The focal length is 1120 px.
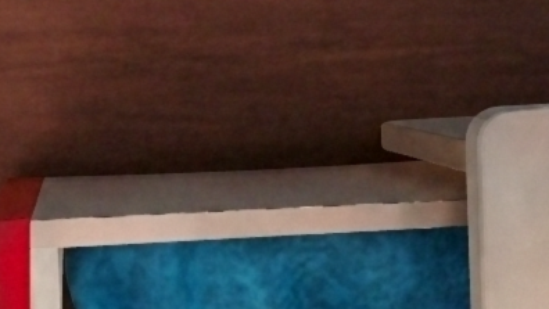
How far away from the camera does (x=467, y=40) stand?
0.323 m

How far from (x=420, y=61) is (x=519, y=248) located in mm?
109

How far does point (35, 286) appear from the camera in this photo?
0.725 feet

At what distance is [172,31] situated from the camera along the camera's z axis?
0.307 meters

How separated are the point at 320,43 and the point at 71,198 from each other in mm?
95

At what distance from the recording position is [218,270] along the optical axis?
10.51 inches

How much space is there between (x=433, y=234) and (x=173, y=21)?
9.7 cm

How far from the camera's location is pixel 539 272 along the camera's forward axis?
22.3 centimetres

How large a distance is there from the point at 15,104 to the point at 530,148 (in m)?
0.146

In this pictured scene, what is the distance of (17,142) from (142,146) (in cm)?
3.4

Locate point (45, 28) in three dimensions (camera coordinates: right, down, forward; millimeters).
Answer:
(-62, -34, 301)

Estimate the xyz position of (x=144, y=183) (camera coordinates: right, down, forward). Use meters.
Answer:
(-0.033, 0.007, 0.284)

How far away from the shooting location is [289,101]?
0.315 meters

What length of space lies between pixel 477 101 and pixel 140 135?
0.098 m

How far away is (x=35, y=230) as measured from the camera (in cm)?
22.0

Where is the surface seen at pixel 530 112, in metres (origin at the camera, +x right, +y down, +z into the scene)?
(0.050, -0.008, 0.220)

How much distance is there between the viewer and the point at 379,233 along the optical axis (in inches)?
10.18

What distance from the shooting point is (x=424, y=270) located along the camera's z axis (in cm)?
26.0
